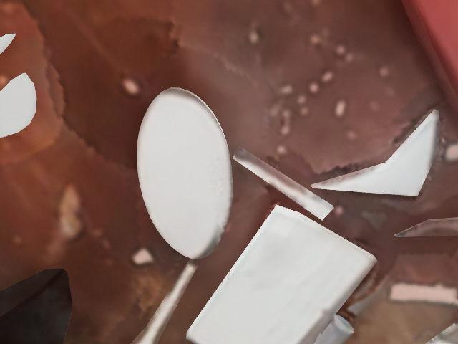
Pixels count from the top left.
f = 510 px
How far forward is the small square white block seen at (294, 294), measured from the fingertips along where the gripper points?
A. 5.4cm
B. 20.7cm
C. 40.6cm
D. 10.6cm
A
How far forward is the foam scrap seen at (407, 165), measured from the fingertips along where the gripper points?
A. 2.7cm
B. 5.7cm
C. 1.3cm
B
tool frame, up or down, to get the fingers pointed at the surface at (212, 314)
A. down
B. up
A
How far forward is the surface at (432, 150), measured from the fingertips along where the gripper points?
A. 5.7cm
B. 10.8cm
A
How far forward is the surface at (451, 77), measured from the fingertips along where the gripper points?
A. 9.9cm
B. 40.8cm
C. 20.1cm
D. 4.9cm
D
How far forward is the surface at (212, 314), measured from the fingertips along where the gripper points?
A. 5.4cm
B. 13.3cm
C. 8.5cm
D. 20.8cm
A
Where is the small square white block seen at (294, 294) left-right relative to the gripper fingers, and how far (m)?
Right: 0.012m.
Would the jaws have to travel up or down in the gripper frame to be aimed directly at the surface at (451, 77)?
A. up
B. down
A
